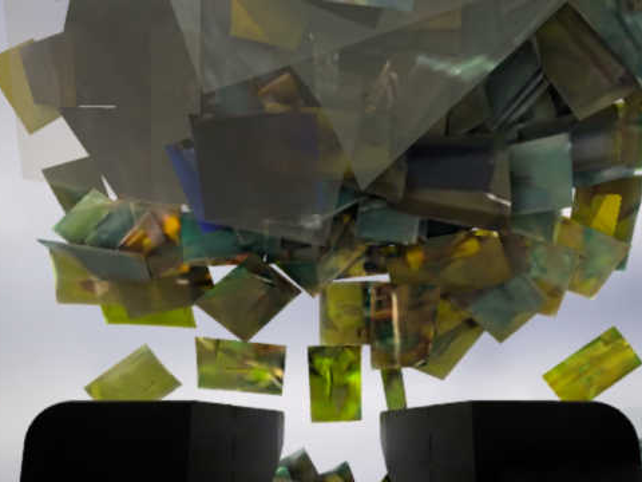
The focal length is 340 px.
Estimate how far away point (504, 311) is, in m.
0.143
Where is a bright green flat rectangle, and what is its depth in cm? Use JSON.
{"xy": [339, 405], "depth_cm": 17.2}
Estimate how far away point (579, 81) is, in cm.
12.7
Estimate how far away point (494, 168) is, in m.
0.128
